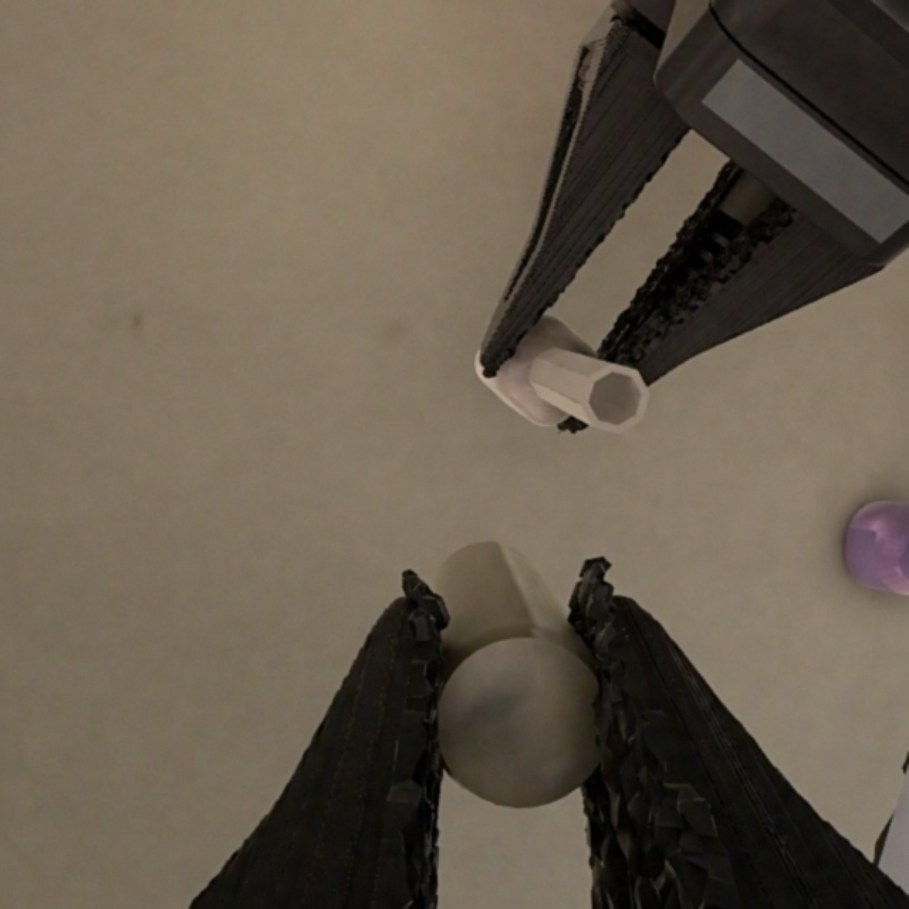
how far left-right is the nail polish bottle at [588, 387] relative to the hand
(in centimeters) 1.8 centimetres to the right
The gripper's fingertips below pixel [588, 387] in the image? yes
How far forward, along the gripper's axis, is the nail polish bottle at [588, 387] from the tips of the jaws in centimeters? 7.3 centimetres
